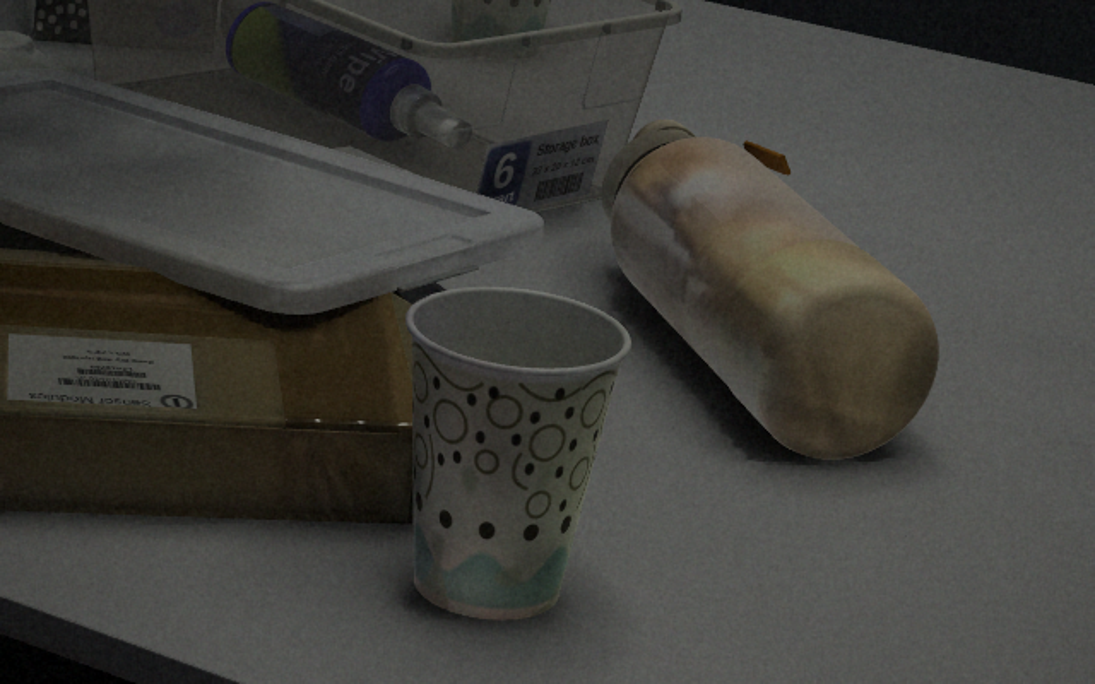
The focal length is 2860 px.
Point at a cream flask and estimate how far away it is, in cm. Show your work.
Location: (769, 327)
Edge pixels: (704, 360), (836, 228)
Span in the image = √((836 - 704)² + (360 - 228)²) = 187 px
True span ≈ 8.8 cm
Depth = focal length · true span / span in the image = 2860 · 8.8 / 187 = 134.6 cm
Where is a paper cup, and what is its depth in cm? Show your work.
Location: (497, 351)
Edge pixels: (518, 289), (518, 618)
Span in the image = 618 - 289 = 329 px
True span ≈ 13.2 cm
Depth = focal length · true span / span in the image = 2860 · 13.2 / 329 = 114.7 cm
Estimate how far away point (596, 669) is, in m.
1.094
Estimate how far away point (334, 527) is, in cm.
118.3
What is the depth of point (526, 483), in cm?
109.2
